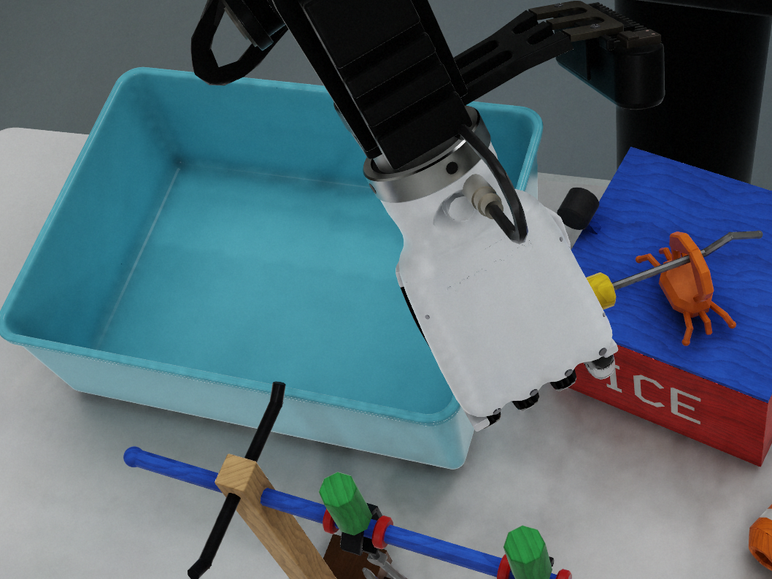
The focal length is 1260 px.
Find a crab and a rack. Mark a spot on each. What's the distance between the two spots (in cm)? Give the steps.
Crab: pixel (694, 290), depth ≈ 70.3 cm
Rack: pixel (292, 550), depth ≈ 64.9 cm
Offset in the image plane ≈ 25.7 cm
Depth offset = 70.3 - 64.9 = 5.4 cm
Straight-line distance = √(offset in the image plane² + depth offset²) = √(25.7² + 5.4²) = 26.3 cm
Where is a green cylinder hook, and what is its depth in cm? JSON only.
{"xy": [358, 515], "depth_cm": 55.8}
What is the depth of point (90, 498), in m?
0.84
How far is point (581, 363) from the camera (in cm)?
76.9
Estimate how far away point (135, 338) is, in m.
0.90
